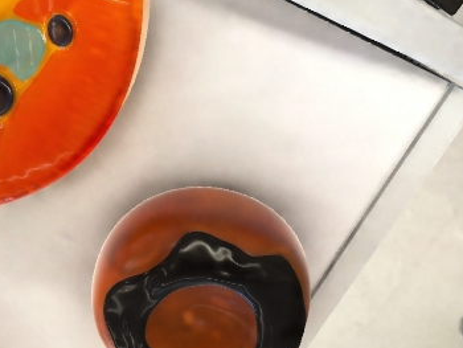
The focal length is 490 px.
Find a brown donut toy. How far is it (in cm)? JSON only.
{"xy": [229, 254], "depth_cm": 11.6}
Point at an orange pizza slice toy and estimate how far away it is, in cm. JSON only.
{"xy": [35, 58], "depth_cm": 10.5}
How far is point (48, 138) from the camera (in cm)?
11.2
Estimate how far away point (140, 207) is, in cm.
12.8
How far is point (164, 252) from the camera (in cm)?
11.6
